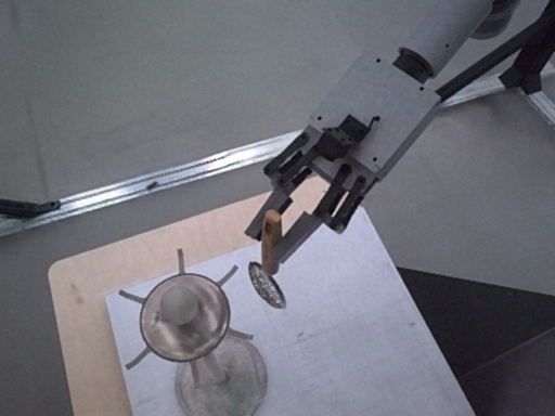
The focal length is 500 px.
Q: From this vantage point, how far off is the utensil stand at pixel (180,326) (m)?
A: 0.44
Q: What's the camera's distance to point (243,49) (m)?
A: 2.01
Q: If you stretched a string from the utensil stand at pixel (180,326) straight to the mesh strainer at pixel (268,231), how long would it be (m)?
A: 0.12
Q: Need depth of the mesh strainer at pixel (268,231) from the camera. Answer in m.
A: 0.49
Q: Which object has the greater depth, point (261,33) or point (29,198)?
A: point (261,33)
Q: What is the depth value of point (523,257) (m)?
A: 1.59
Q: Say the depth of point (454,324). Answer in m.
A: 1.04
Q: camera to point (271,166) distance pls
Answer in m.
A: 0.50
